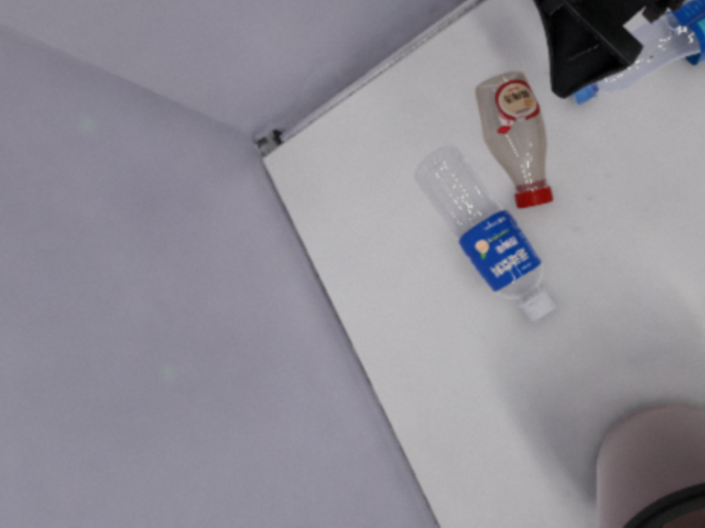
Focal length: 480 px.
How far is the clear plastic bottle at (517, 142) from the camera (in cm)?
51.1
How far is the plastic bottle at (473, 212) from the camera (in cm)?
50.9
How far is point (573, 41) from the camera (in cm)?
33.1
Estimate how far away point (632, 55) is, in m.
0.30
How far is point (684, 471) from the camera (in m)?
0.31
